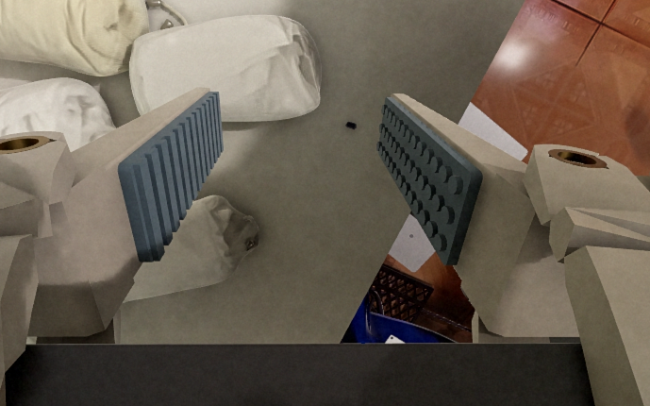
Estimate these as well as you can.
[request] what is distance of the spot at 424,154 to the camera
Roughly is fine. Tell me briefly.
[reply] The spot at 424,154 is at a depth of 7 centimeters.
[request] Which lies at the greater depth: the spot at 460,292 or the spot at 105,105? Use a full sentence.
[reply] Between the spot at 105,105 and the spot at 460,292, the one that lies farther from the camera is the spot at 460,292.
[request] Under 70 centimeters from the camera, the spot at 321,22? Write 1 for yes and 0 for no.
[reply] 1
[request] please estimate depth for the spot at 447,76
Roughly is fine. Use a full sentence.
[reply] The distance from the camera to the spot at 447,76 is 33 centimeters.
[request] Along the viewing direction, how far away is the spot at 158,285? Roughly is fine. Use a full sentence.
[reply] In camera coordinates, the spot at 158,285 has a depth of 33 centimeters.
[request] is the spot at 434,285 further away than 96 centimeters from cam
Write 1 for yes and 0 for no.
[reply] 1
